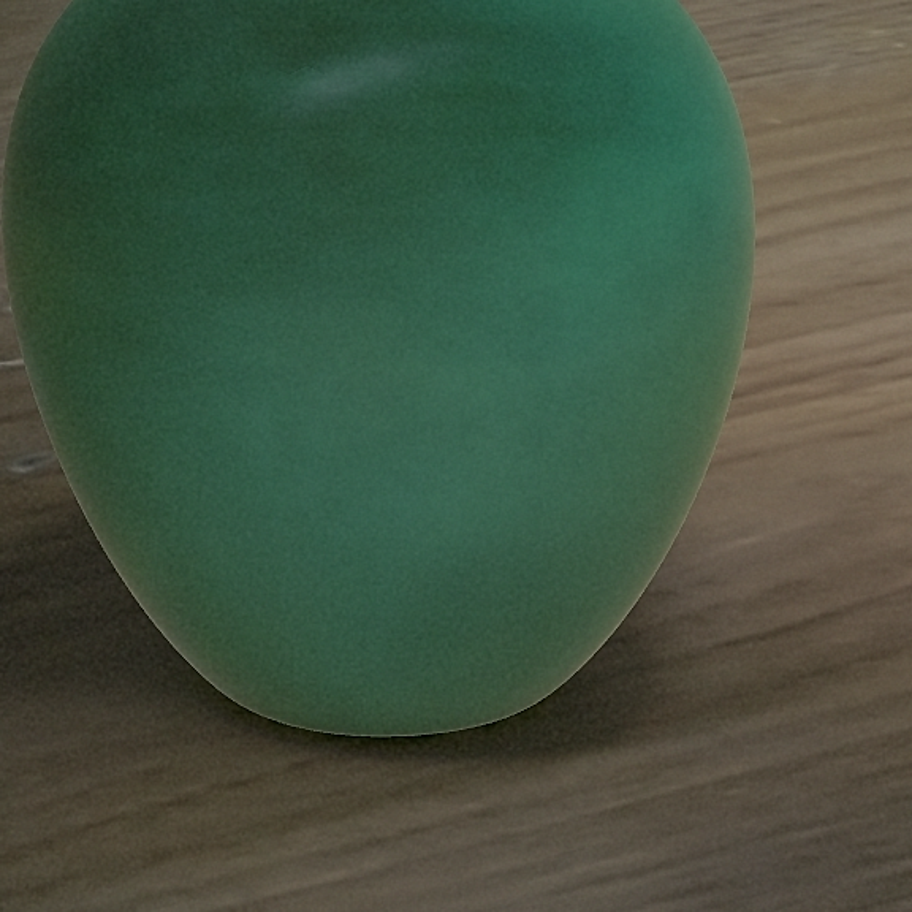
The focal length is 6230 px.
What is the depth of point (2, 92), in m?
0.73
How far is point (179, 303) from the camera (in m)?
0.56
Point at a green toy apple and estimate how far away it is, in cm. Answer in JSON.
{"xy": [301, 407], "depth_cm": 56.0}
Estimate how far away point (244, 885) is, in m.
0.57
